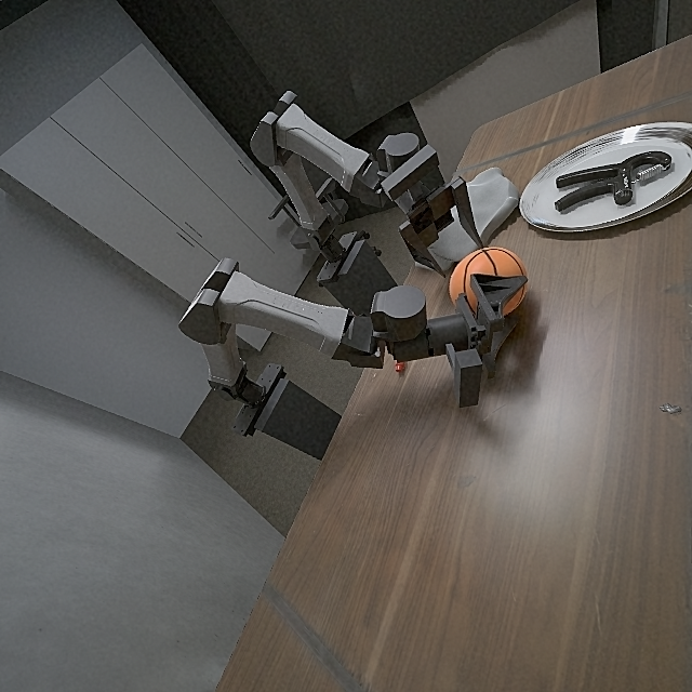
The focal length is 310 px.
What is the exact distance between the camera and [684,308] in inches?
15.13

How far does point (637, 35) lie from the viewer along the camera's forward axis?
1379 mm

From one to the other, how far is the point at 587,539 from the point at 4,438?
5.567 feet

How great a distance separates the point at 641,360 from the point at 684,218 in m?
0.240

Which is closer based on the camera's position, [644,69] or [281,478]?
[644,69]

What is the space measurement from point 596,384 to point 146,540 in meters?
1.195

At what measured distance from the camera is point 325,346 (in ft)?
1.537

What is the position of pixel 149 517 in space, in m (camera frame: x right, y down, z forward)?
(-0.686, 0.599, 1.087)

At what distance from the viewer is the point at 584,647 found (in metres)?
0.287

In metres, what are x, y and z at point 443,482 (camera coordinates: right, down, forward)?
(0.138, 0.193, 0.438)

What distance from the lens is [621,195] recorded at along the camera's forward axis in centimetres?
49.7

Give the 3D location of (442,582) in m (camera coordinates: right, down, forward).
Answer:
(0.117, 0.286, 0.376)

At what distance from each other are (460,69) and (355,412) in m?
2.052

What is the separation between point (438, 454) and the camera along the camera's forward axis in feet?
1.525

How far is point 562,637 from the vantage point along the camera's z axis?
0.298m

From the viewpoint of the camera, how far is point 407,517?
0.442 metres

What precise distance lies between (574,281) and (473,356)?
0.263 meters

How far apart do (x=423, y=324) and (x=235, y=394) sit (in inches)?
19.67

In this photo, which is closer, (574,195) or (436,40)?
(574,195)

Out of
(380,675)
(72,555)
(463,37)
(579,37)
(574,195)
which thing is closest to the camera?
(380,675)

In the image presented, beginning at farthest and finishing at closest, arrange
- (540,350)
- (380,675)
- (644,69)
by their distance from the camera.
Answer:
1. (644,69)
2. (540,350)
3. (380,675)

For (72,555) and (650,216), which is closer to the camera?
(650,216)

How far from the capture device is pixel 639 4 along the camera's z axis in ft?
4.293
